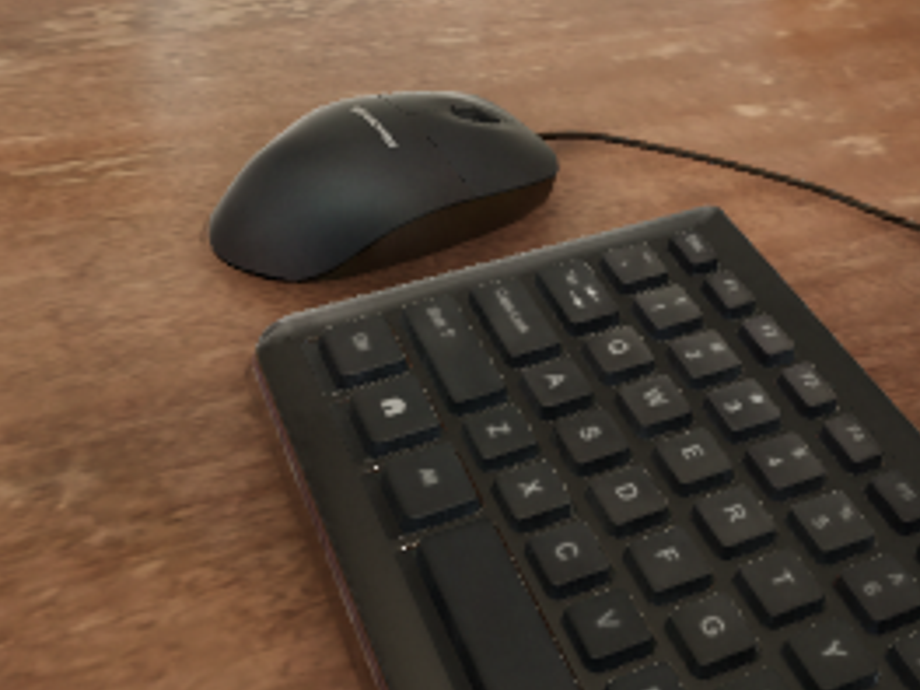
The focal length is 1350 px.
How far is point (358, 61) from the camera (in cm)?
47.8
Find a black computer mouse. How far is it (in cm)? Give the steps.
Location: (379, 201)
Edge pixels: (209, 228), (534, 135)
Size in the image = √((534 − 209)² + (228 − 135)²) = 338 px
Real size ≈ 10.2 cm
Depth = focal length × real size / size in the image = 1350 × 10.2 / 338 = 40.7 cm
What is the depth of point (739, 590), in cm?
28.4
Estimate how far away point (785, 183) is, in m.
0.443
